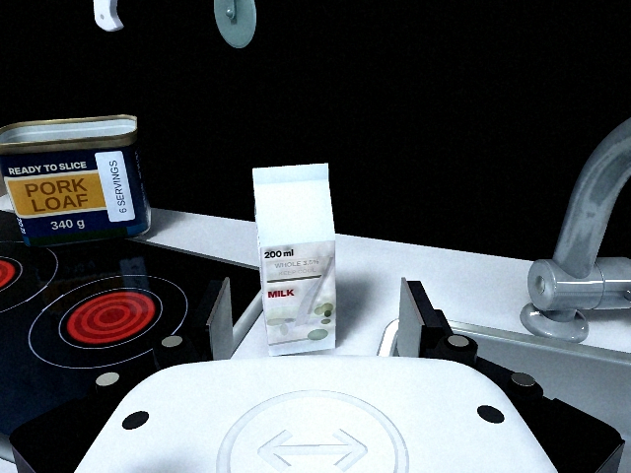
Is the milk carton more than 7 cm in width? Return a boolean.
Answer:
False
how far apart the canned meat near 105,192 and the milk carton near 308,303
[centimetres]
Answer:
About 19.6 cm
